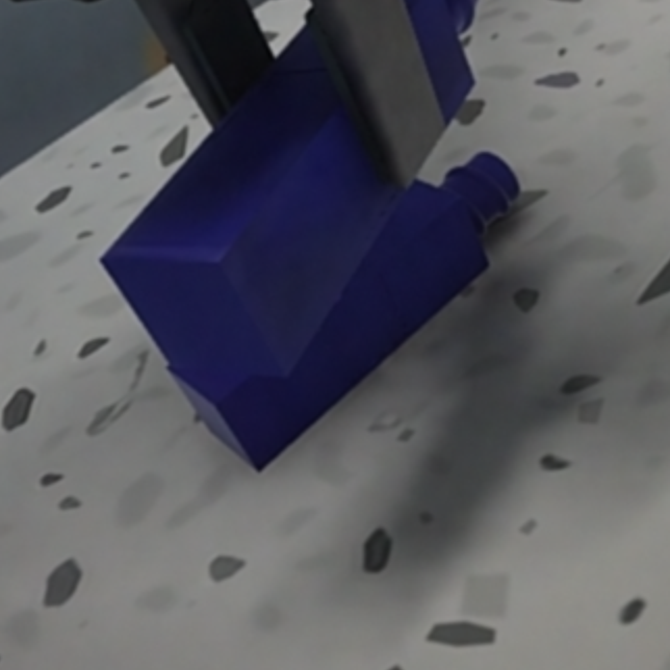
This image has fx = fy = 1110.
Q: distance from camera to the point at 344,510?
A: 31.1cm
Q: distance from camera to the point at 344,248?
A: 22.8cm
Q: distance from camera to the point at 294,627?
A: 29.0cm
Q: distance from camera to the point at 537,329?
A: 33.1cm
